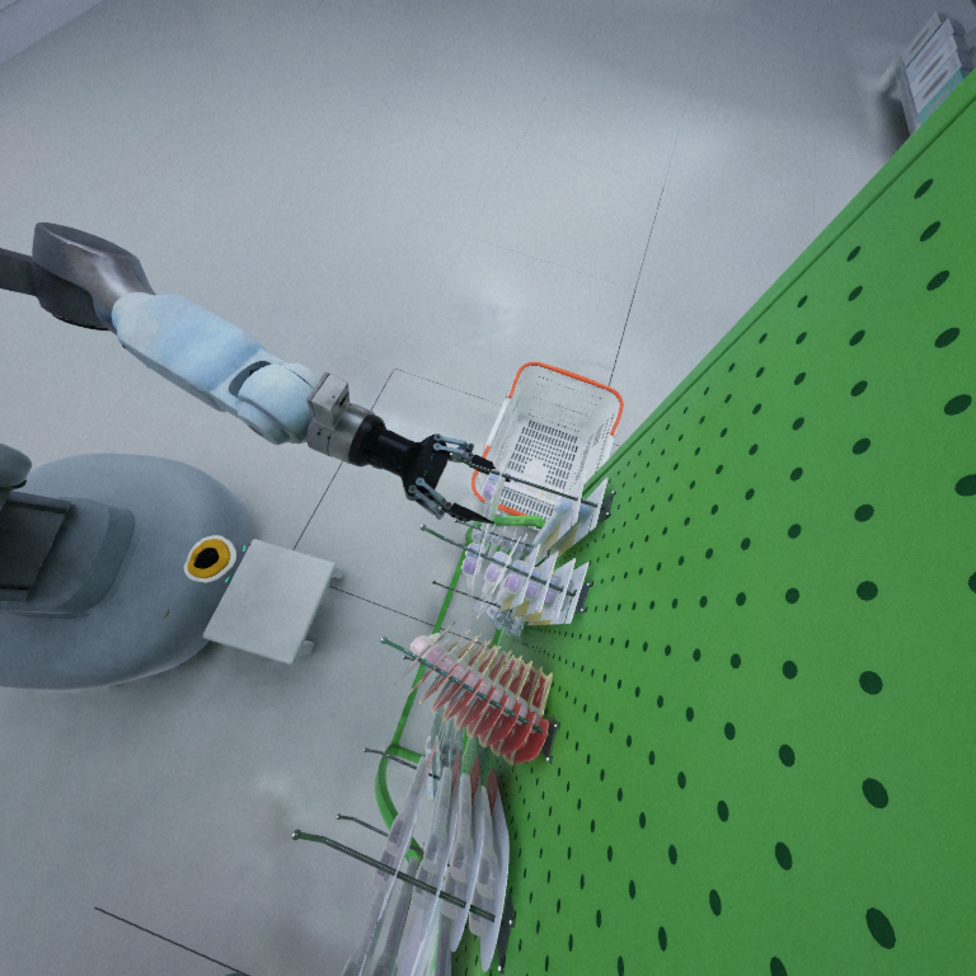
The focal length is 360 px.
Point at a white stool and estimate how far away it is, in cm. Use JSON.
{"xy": [273, 573], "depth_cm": 90.2}
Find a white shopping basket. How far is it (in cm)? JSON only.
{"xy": [544, 465], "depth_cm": 126.5}
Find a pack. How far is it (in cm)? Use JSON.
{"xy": [447, 812], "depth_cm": 36.2}
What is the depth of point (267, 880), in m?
0.841
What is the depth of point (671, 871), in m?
0.137
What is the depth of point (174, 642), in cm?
82.8
